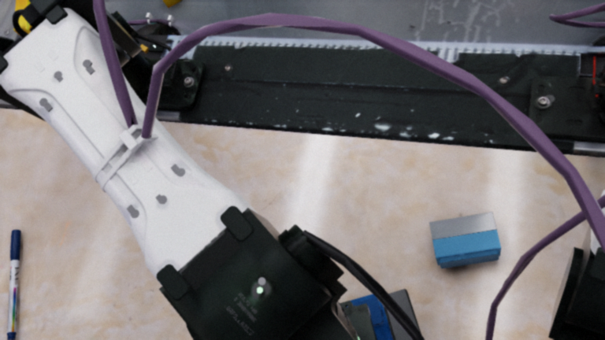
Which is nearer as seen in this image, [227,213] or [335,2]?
[227,213]

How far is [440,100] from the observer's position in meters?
0.678

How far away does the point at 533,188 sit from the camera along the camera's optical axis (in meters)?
0.613

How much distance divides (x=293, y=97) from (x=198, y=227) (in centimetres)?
43.3

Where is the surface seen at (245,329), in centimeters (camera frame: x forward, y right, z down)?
(31.1, -3.1, 8.5)

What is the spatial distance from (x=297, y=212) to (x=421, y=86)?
20.9 centimetres

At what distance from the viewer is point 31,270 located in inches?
29.45

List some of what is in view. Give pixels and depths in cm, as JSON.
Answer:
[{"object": "white marker", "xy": [14, 290], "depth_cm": 73.3}]

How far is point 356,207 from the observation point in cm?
66.0

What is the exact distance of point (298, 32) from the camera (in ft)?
2.538

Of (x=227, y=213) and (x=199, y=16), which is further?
(x=199, y=16)

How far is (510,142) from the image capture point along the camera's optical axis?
2.086 ft

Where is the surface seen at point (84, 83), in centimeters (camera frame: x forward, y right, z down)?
(34.9, -13.1, -5.2)

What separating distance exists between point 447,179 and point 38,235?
527mm

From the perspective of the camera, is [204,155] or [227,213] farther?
[204,155]

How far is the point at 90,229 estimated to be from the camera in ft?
2.451

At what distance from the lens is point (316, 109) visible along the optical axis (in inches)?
28.34

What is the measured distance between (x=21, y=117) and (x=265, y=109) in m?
0.383
